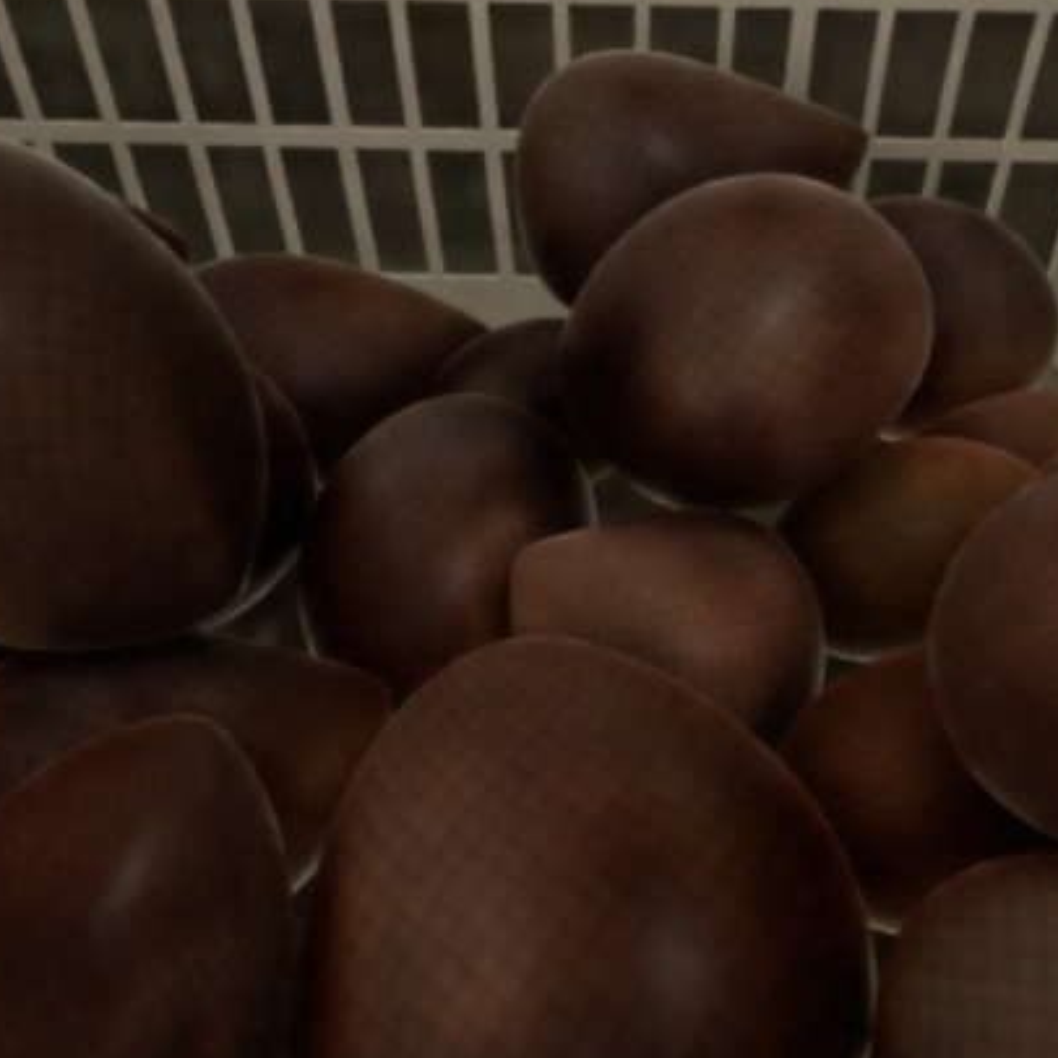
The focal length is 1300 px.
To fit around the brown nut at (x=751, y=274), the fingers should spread 55 mm.
